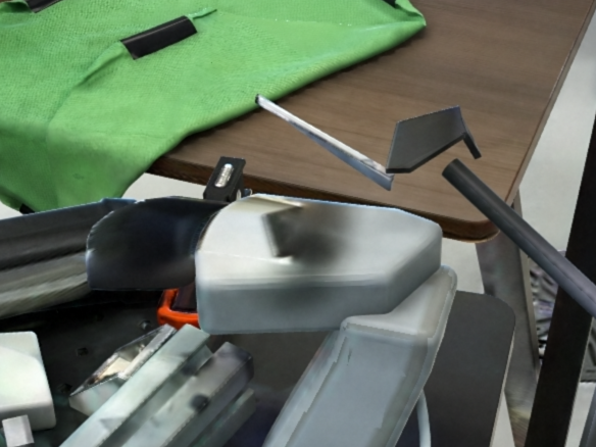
In this picture, how far from the camera is the white charger at [2, 364] (m)? Answer in JSON.
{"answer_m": 0.747}
How far back from the lens is the surface at [80, 429] (m)? Answer in JSON.
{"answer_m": 0.687}
Report the depth value at the green cloth at [82, 47]. Give it in m. Answer in JSON.
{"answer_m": 1.041}
hey which is further back, the light grey gadget at [356, 405] or the surface at [250, 168]
Answer in JSON.
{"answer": "surface at [250, 168]"}
I'd like to know the distance between the green cloth at [82, 47] and the light grey gadget at [356, 405]. Give it in m. Answer in JSON.
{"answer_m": 0.469}
Need depth of the surface at [491, 21] from the camera. Give it in m. Answer in JSON.
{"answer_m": 1.060}
What's the depth of the surface at [230, 149] in this frame (m)? Answer in JSON.
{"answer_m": 0.956}
depth of the surface at [265, 169]
Give it in m. Answer in JSON.
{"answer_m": 0.940}
